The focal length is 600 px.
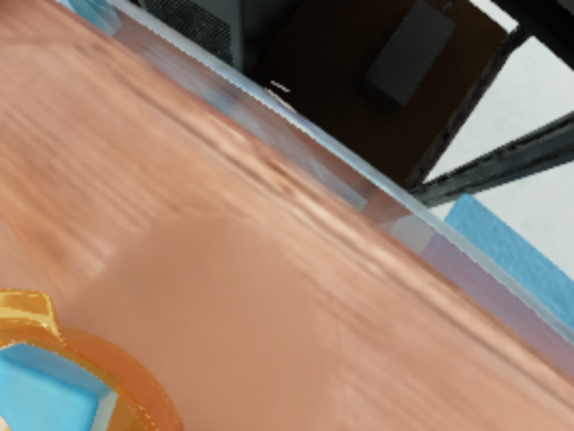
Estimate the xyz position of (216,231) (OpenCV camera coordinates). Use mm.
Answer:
(-24, 5, 200)

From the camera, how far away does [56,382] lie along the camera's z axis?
132 mm

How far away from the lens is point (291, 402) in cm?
19.7

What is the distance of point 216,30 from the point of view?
61.6cm

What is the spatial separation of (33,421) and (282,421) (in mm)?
91

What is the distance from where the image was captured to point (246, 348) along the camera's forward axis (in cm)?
19.7

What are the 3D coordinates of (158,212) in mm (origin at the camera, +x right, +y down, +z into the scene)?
(-43, -1, 199)

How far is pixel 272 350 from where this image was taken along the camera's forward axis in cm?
19.8

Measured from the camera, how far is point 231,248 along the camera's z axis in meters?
0.200

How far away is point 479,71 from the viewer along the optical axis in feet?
2.484

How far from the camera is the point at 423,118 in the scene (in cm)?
74.6

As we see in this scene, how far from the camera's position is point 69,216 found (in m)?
0.197

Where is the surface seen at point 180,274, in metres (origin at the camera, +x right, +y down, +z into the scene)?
(-0.036, 0.020, 0.198)

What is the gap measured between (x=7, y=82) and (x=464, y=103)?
665mm

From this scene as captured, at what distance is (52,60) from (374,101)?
22.94 inches
